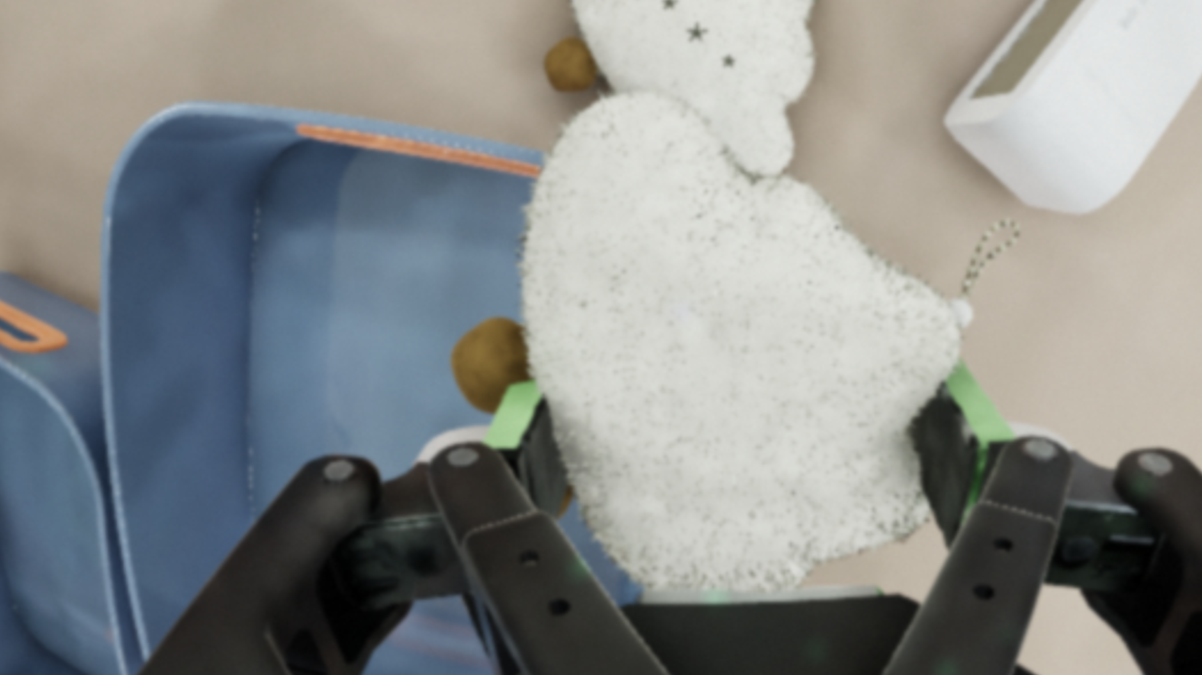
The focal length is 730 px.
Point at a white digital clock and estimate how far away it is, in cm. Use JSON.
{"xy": [1155, 26], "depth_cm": 19.8}
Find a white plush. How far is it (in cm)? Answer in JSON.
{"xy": [781, 358], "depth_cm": 11.4}
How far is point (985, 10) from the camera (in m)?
0.263
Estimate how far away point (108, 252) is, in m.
0.174
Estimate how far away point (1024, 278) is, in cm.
28.3
